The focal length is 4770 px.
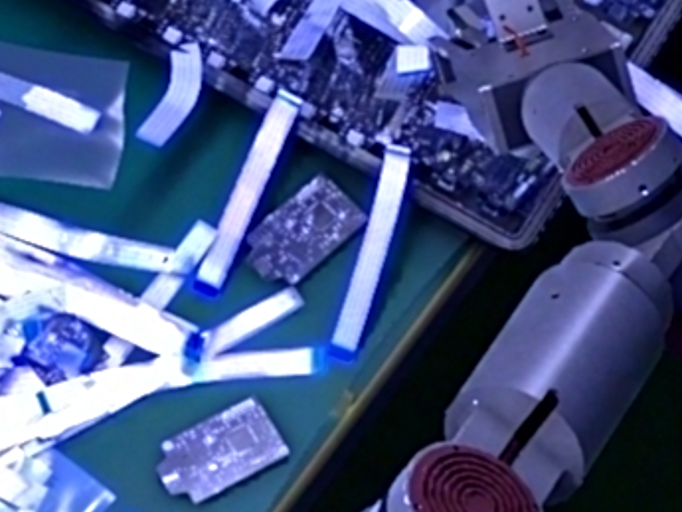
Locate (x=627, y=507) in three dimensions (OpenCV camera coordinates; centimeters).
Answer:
(21.9, 19.2, 364.3)

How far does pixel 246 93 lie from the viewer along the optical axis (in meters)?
2.800

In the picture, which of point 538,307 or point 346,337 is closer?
point 538,307

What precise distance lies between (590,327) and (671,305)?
7.6 centimetres

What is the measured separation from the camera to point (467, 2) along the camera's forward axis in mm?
2855

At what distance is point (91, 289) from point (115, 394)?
6.6cm

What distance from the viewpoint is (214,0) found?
9.301 ft

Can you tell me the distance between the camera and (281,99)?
276.7 cm

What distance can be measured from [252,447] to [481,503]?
0.504 m

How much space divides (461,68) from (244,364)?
0.264m

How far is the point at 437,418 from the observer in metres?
3.666

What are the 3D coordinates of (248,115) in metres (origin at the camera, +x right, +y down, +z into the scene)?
(-0.055, -0.083, 2.826)

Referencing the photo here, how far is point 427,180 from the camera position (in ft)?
9.217

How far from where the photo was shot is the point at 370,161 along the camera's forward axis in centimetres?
278.6

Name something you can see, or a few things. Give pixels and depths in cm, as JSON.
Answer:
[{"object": "circuit board", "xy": [194, 457], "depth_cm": 273.1}]

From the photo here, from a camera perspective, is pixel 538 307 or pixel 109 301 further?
pixel 109 301

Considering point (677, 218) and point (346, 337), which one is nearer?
point (677, 218)

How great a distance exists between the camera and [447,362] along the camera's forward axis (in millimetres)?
3684
